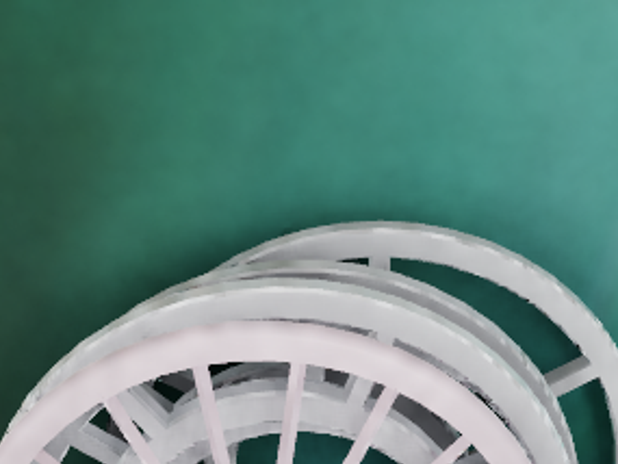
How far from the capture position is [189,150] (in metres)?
0.131

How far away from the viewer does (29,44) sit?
12.7 cm

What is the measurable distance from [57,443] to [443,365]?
0.034 metres

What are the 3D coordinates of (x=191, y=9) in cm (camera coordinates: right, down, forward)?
(-1.0, -1.9, 12.5)

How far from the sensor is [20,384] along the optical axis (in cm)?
14.1

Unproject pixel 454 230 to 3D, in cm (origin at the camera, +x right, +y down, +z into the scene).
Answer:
(1.3, 0.0, 13.0)

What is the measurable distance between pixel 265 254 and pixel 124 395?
0.019 metres

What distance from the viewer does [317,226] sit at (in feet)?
0.438

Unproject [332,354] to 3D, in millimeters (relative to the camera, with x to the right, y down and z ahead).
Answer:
(2, 10, 115)

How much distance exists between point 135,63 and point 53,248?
20 mm

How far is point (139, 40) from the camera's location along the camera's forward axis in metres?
0.127

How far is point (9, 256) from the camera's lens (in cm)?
13.5

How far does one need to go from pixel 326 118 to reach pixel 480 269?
0.064 ft

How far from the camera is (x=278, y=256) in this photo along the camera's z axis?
0.130 metres

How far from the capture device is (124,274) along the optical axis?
0.136 meters

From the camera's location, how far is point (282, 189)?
0.132 meters

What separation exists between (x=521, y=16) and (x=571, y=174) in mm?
16
